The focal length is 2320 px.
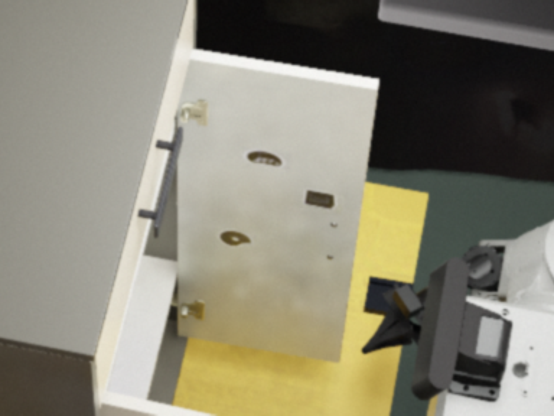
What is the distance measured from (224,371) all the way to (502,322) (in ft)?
3.448

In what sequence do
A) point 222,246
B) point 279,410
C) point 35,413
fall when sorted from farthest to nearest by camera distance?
point 279,410 → point 222,246 → point 35,413

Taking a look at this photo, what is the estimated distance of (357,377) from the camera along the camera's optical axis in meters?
3.761

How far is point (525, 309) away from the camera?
9.408 ft

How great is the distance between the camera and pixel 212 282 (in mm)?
3457

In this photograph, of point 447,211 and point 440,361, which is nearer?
point 440,361

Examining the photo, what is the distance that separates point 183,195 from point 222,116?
0.772 ft

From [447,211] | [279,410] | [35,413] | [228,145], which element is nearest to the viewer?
[35,413]

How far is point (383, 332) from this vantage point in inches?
137.83

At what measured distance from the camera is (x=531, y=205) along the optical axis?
15.741 ft

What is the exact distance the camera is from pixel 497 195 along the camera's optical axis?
15.770 ft

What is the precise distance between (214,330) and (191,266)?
203 mm

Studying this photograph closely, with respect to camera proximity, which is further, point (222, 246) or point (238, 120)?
point (222, 246)

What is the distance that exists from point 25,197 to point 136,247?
0.612 ft

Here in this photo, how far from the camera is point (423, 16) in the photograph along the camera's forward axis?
4.807ft

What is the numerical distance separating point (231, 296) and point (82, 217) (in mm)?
899

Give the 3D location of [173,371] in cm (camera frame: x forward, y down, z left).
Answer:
(360.8, 25.5, 16.1)

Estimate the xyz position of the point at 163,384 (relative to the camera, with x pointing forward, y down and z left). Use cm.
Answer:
(359.6, 27.5, 17.6)

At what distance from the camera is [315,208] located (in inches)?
126.41

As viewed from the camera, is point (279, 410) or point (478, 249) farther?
point (279, 410)

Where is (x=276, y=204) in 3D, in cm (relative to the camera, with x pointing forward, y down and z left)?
(321.9, -0.5, 0.1)

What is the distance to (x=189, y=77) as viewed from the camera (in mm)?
2970

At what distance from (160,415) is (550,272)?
0.581 meters
